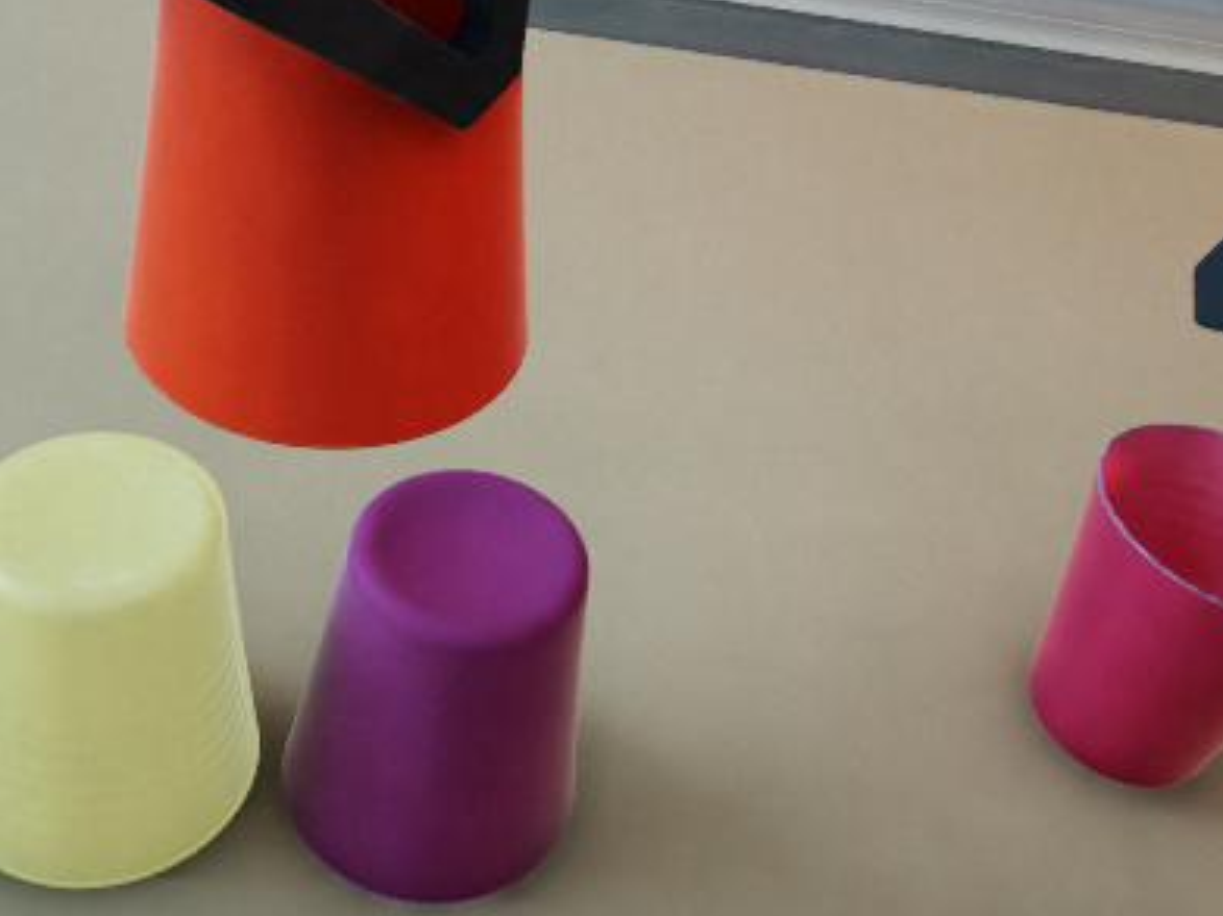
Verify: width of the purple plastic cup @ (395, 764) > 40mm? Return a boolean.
true

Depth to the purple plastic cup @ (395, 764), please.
326mm

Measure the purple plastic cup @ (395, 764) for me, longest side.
104mm

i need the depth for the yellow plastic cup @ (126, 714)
311mm

